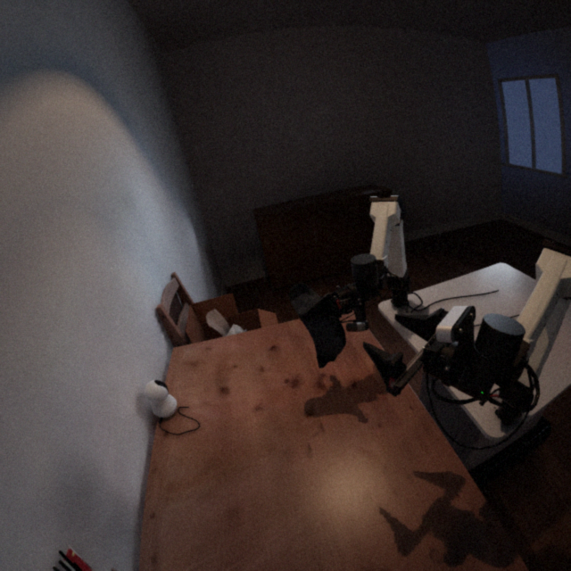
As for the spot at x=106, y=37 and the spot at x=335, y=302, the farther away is the spot at x=106, y=37.
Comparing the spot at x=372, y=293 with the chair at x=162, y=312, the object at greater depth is the chair at x=162, y=312.
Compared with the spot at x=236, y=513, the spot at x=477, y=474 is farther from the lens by 14.5 in.
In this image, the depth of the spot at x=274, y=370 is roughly 35.6 in.
